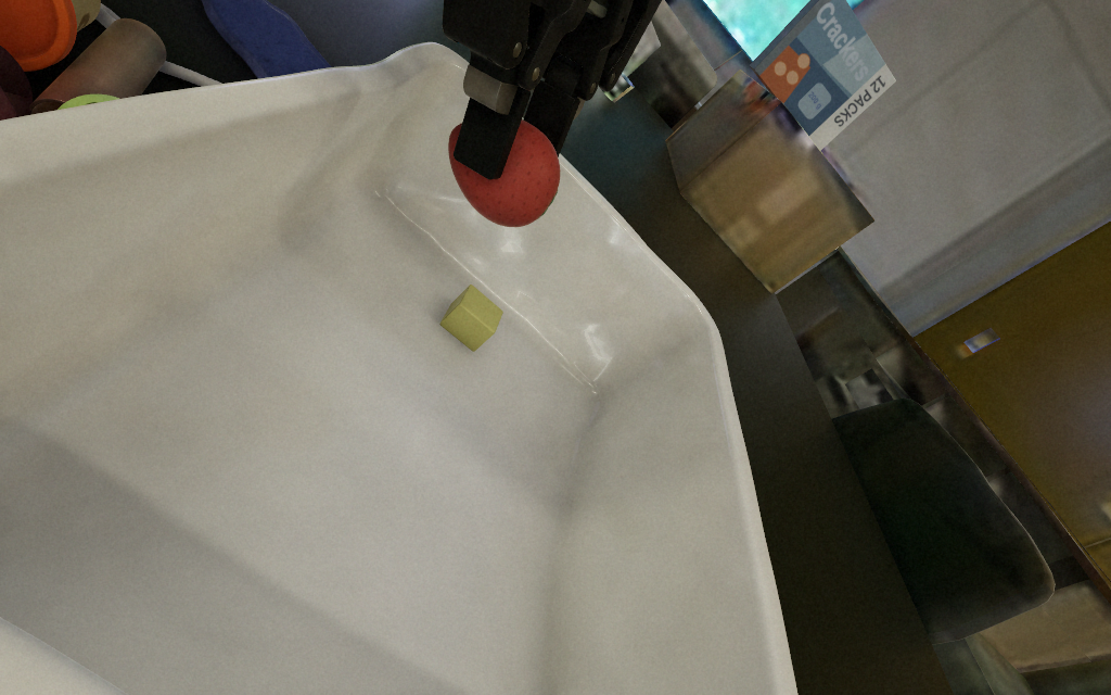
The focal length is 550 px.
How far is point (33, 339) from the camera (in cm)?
15.5
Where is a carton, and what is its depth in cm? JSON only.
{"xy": [729, 182], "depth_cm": 131.1}
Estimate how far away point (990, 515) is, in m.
0.75
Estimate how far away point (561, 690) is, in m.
0.23
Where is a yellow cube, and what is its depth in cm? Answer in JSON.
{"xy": [481, 313], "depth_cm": 33.4}
